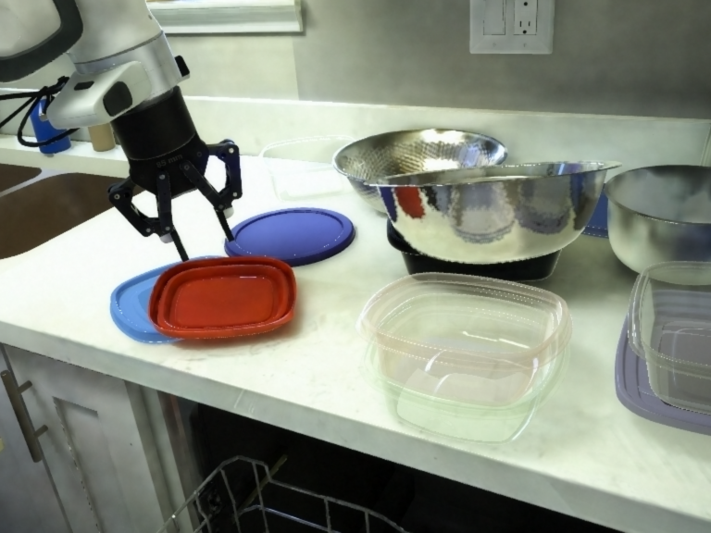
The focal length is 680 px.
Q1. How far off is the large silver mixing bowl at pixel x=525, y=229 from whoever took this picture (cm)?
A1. 69.5 cm

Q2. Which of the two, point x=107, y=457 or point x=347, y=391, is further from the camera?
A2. Point x=107, y=457

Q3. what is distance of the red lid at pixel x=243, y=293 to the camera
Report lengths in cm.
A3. 82.0 cm

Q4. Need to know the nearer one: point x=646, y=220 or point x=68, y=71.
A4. Point x=646, y=220

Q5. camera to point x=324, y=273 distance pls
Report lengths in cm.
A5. 88.5 cm

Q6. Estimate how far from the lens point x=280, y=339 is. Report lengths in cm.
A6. 75.4 cm

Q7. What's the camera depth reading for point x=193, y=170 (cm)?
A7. 68.5 cm

